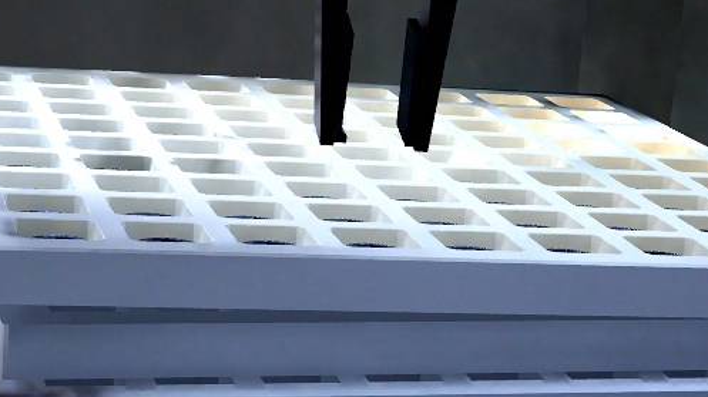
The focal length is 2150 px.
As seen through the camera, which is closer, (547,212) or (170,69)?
(547,212)

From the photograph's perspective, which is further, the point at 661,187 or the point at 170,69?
the point at 170,69

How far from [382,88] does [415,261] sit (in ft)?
1.093

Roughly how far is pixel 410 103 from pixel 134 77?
353 mm

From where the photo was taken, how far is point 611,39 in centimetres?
131.0

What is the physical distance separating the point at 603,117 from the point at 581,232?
10.51 inches

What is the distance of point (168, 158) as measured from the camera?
82.0 centimetres

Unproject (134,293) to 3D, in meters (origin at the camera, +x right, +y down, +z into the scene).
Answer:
(-0.069, 0.030, 0.679)

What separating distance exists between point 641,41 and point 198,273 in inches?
26.72

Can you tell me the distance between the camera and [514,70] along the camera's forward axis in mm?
1314

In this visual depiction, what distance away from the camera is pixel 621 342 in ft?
2.426

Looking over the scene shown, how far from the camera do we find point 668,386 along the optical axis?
73.0cm

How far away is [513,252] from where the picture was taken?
0.719m

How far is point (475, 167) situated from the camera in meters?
0.858

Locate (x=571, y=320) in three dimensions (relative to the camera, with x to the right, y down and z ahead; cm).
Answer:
(7.4, 4.2, 73.3)

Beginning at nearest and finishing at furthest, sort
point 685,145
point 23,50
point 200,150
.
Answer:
point 200,150 < point 685,145 < point 23,50

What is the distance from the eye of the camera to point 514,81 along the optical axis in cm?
131.5

